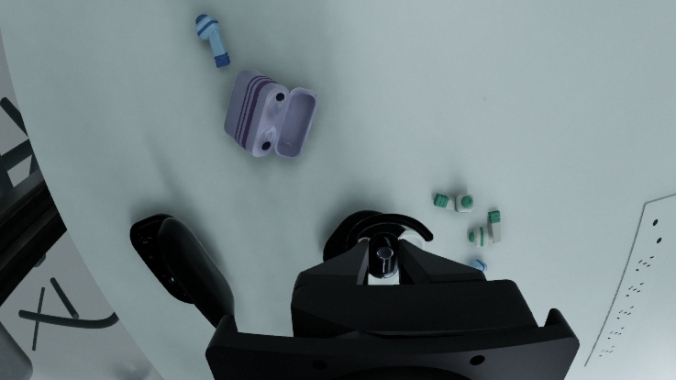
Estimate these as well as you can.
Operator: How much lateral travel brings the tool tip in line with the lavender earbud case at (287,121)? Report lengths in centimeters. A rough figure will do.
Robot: For the lavender earbud case at (287,121): 6 cm to the left.
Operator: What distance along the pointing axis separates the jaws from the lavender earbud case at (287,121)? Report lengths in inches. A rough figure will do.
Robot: About 3 in, forward only.
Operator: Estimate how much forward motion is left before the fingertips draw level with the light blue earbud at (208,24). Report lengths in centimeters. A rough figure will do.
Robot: Around 6 cm forward.
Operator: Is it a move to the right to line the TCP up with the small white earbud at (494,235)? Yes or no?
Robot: yes
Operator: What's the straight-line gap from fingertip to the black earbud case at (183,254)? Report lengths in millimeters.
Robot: Distance is 134 mm.
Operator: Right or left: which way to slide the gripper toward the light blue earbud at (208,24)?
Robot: left
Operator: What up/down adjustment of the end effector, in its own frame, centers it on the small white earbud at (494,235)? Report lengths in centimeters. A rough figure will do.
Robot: For the arm to point straight at the small white earbud at (494,235), its up/down shift in the gripper's own frame is 4 cm down.
